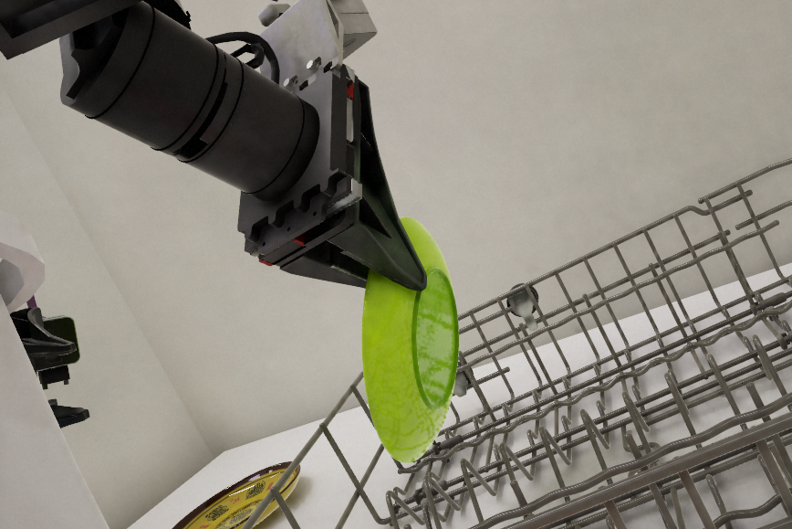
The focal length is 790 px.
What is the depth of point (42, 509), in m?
0.050
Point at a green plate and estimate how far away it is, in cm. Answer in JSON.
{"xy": [428, 341], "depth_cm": 47.8}
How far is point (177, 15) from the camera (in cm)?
39.0
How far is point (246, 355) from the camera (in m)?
1.071
